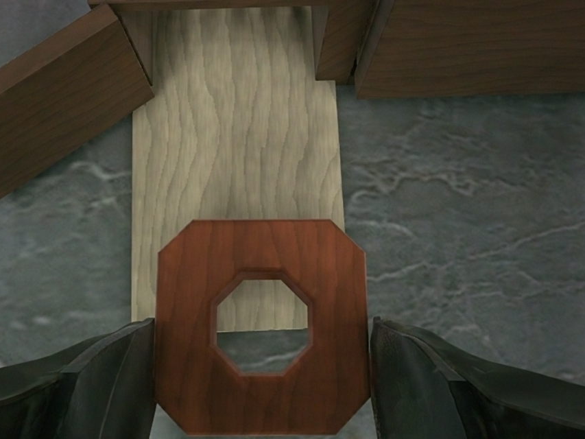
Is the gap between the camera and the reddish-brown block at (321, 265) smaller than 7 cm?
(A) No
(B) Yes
A
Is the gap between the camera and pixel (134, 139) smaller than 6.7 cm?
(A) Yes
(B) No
B
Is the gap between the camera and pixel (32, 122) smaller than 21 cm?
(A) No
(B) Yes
B
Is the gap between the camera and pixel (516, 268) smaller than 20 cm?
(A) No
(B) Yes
B
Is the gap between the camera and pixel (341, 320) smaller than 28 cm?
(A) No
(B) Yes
B
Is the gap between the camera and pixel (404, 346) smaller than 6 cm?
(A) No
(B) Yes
A
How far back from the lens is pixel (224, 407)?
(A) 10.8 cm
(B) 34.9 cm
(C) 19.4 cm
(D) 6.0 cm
A
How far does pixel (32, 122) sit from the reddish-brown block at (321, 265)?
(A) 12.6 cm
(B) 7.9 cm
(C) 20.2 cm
B
